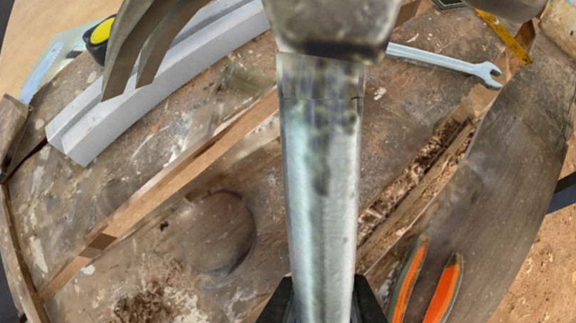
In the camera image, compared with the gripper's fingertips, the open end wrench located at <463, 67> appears higher.
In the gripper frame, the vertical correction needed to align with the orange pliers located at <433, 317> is 15.0 cm down.
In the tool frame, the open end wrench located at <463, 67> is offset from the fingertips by 19.3 cm right, 3.0 cm up and 31.1 cm forward.
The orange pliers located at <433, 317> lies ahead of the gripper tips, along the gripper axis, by 6.4 cm.
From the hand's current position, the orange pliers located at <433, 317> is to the right.
